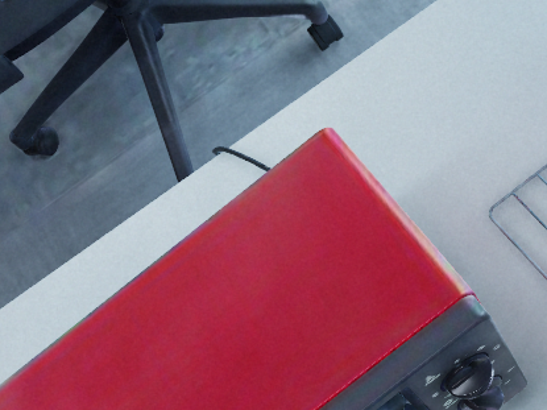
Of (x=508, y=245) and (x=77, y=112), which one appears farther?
(x=77, y=112)

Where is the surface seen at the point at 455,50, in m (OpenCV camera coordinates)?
(0.164, -0.139, 0.972)

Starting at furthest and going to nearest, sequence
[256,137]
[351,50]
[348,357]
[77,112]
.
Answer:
[77,112] → [351,50] → [256,137] → [348,357]

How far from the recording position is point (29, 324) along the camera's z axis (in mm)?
1015

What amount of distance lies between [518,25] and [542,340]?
29.1cm

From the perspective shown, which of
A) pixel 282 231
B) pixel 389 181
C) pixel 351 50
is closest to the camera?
pixel 282 231

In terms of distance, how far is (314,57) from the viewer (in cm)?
191.4

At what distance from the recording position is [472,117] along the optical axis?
0.939m

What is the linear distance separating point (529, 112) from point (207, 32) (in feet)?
3.869

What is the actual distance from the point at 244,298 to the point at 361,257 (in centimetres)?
8.4

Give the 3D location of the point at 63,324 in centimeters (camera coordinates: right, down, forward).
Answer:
(-19.7, 11.3, 100.1)

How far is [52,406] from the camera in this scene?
2.412 ft

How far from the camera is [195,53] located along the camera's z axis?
6.602 feet

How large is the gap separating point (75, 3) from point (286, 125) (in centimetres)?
64.8

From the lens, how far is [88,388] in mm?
731

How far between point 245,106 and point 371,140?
97.6 cm

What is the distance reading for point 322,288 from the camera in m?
0.700

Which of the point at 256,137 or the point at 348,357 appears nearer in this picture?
the point at 348,357

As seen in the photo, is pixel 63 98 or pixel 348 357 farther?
pixel 63 98

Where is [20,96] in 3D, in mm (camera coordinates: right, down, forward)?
(-507, -217, 2125)

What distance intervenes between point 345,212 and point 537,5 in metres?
0.358

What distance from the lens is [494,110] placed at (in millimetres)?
934

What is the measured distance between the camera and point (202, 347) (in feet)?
2.340
